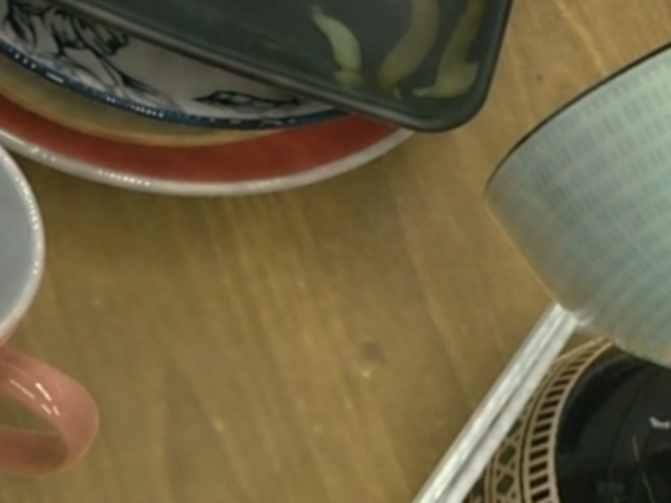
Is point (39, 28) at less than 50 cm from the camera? no
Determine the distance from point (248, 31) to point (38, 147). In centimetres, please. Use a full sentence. Taking depth into account, point (248, 31) and point (38, 147) are 6.1 cm apart.
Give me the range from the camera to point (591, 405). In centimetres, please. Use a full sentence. Point (591, 405) appears at a camera distance of 95.5 cm.
